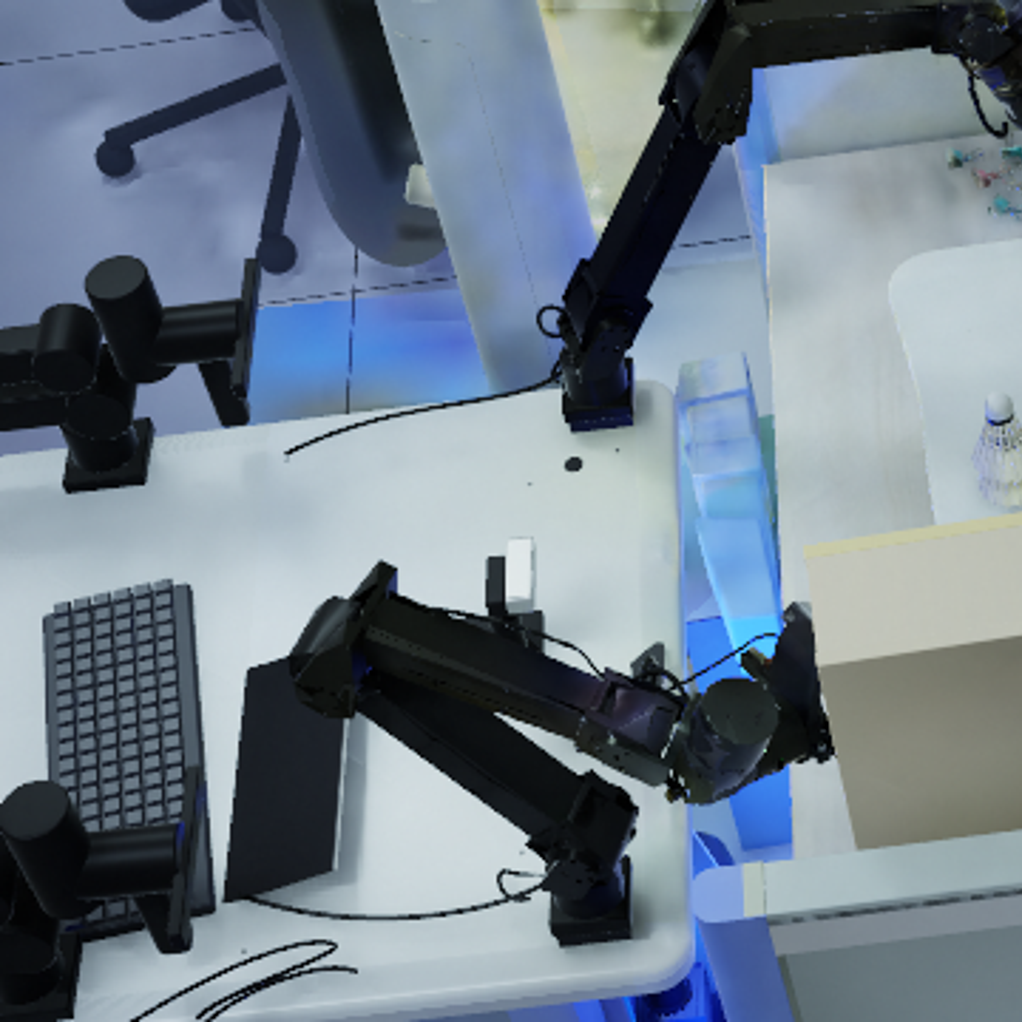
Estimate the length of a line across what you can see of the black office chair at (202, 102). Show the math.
Physical size ~ 27.9 cm
Opposite edges: (96, 163), (264, 68)
Size in the image = sqrt((264 - 96)**2 + (163 - 68)**2) = 193 px
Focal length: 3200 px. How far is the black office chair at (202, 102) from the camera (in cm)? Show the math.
Depth = focal length * physical size / size in the image = 3200 * 27.9 / 193 = 462.6 cm
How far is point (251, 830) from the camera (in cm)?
279.8
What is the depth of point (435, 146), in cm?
317.3
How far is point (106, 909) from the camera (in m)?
2.75
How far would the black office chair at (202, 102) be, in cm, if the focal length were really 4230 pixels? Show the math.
Depth = focal length * physical size / size in the image = 4230 * 27.9 / 193 = 611.5 cm
